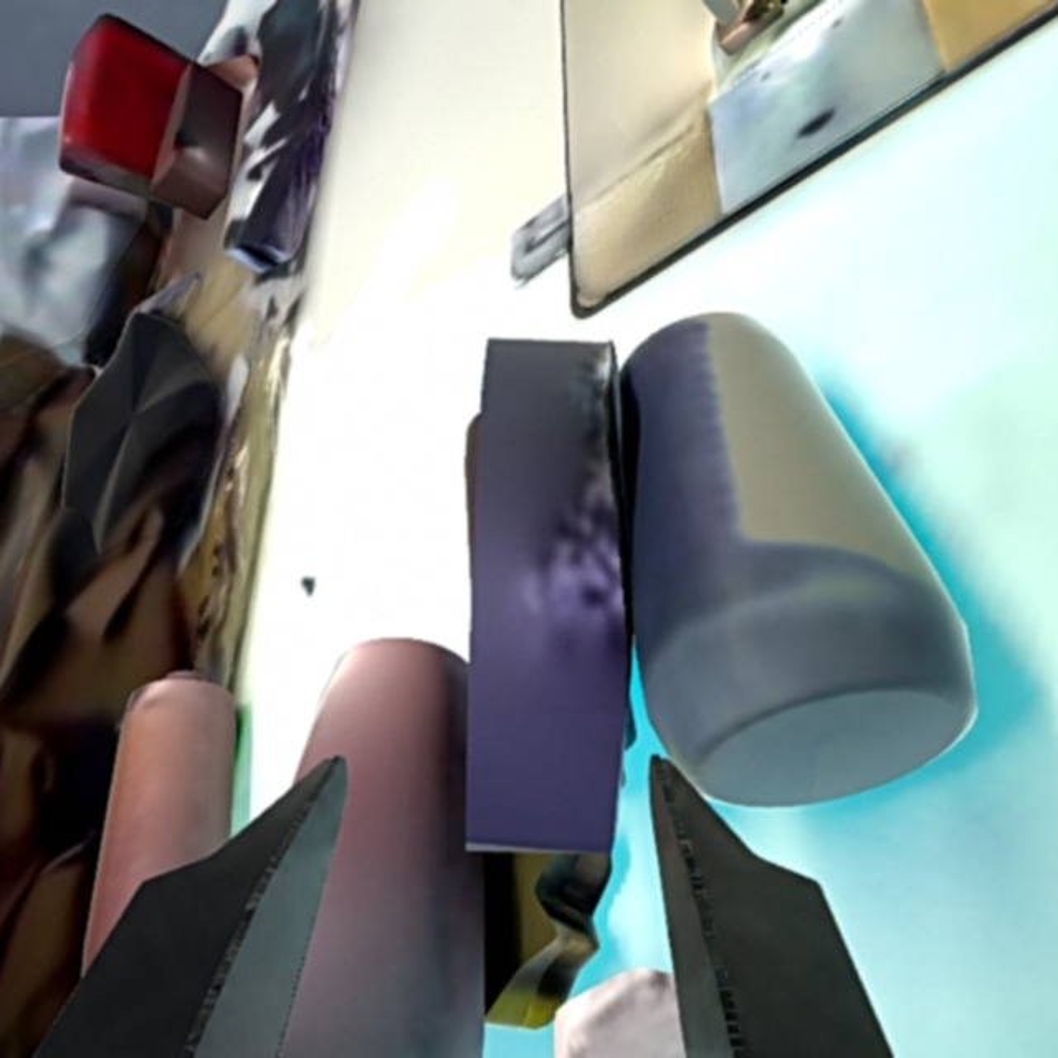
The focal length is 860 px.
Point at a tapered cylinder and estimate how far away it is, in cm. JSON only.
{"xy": [776, 630], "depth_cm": 14.0}
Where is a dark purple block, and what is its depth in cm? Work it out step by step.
Location: (516, 767)
Edge pixels: (546, 852), (556, 340)
Size in the image = √((556 − 546)² + (852 − 340)²) = 512 px
True size ≈ 11.3 cm
Distance from the camera = focal length × true size ÷ size in the image = 860 × 11.3 ÷ 512 = 19.0 cm
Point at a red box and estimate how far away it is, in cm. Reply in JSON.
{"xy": [147, 86], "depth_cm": 70.1}
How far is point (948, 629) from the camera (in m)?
0.144
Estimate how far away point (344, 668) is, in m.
0.241
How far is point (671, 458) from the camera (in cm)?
17.4
